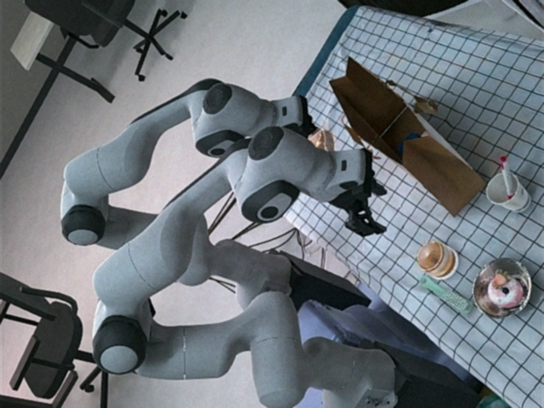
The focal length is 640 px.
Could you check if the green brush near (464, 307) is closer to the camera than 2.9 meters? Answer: Yes.
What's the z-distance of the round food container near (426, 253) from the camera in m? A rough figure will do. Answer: Around 1.5 meters.
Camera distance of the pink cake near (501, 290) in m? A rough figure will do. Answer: Around 1.4 meters.
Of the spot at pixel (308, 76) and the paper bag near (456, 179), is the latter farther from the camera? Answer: No.
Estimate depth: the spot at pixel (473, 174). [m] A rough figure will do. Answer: Around 1.5 meters.
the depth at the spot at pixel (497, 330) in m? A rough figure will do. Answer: Around 1.4 meters.
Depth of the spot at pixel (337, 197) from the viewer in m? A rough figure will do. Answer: Around 1.2 meters.
